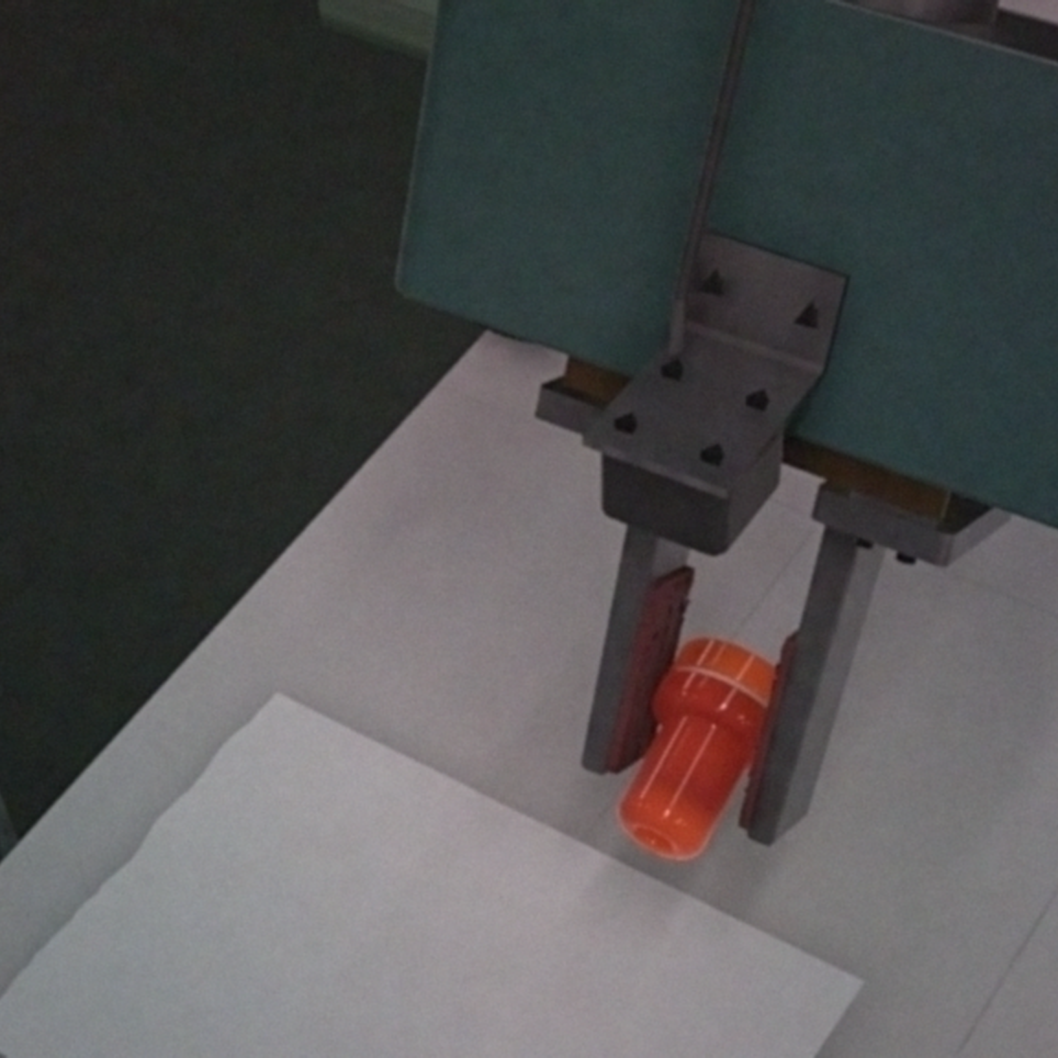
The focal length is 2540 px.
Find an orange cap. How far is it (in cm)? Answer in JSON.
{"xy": [726, 652], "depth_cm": 47.9}
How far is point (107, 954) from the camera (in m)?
0.523
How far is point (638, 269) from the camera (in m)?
0.443
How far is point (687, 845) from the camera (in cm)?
47.1
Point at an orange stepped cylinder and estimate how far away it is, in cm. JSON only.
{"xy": [719, 706], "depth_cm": 47.4}
